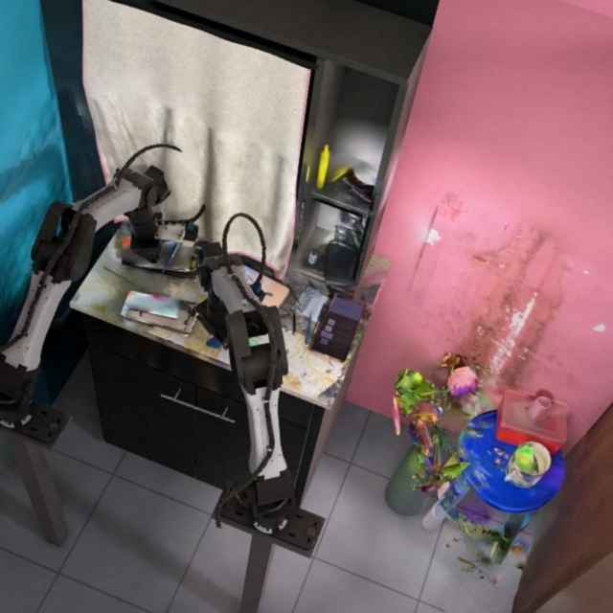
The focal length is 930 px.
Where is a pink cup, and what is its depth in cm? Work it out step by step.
Pixel: (537, 410)
Edges: (534, 419), (544, 397)
Span in the image = sqrt((544 - 534)^2 + (419 - 397)^2) = 24 px
Actual span: about 6.3 cm
Distance from the camera = focal length * actual span / span in the image = 930 * 6.3 / 24 = 244.1 cm
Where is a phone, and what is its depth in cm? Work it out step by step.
Pixel: (338, 317)
Edges: (321, 320), (356, 335)
Span in the image = sqrt((356 - 321)^2 + (335 - 320)^2) = 38 px
Actual span: about 8.4 cm
Distance from the camera = focal length * actual span / span in the image = 930 * 8.4 / 38 = 205.6 cm
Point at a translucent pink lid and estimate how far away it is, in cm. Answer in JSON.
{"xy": [510, 413], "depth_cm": 236.8}
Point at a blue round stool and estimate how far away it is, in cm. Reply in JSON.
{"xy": [506, 492], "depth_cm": 232.7}
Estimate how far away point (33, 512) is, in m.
2.513
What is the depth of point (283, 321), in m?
2.083
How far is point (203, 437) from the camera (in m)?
2.349
